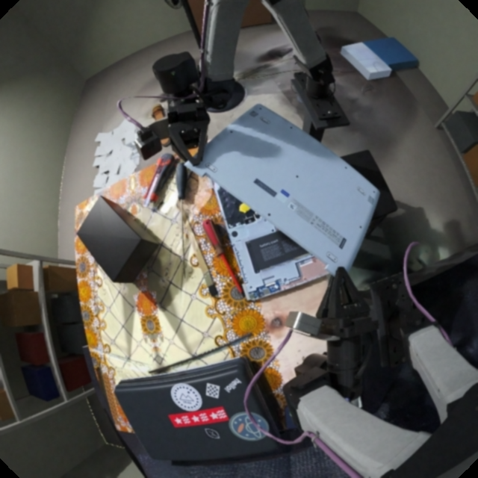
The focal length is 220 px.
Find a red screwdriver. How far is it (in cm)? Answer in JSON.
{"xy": [212, 234], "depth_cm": 49.7}
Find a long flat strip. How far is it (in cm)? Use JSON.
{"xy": [205, 275], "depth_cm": 50.7}
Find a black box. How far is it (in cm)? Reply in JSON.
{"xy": [107, 243], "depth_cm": 47.2}
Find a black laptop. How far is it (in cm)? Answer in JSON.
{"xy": [216, 366], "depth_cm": 43.9}
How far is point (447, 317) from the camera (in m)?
0.63
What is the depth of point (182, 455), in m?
0.37
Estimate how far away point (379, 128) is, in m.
1.42
